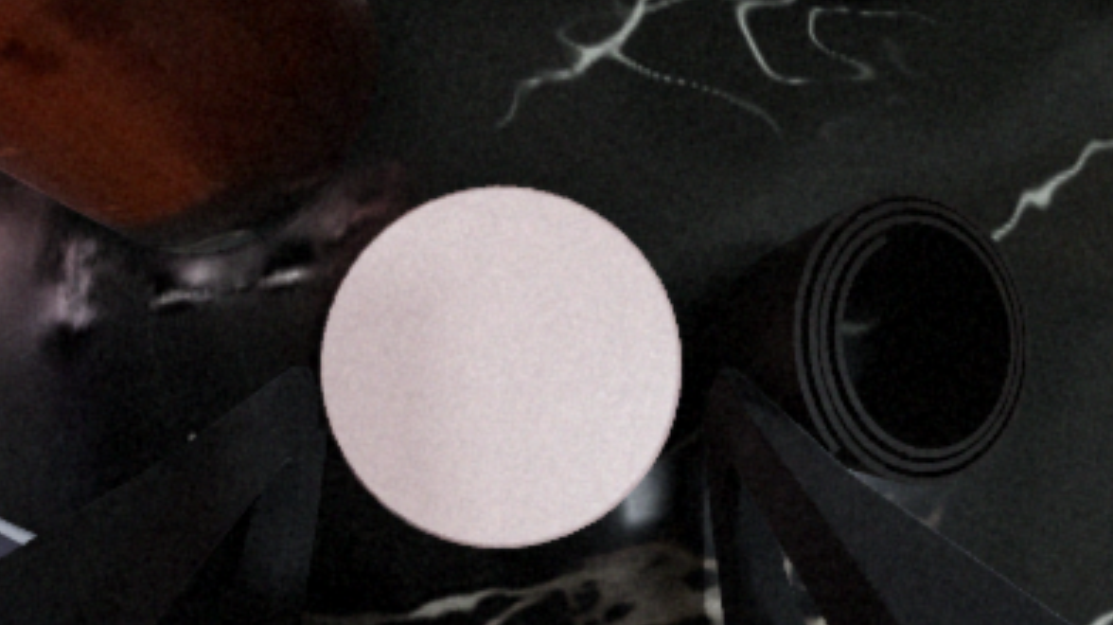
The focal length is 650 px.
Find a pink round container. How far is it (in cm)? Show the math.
Pixel: (532, 342)
Edges: (318, 367), (681, 367)
Apparent span = 681 - 318 = 363 px
Real span: about 5.0 cm
Depth = focal length * real span / apparent span = 650 * 5.0 / 363 = 9.0 cm
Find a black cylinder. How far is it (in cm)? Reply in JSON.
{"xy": [952, 393], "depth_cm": 8.5}
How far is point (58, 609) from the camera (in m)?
0.039
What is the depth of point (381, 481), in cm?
8.4
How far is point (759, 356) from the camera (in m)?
0.087
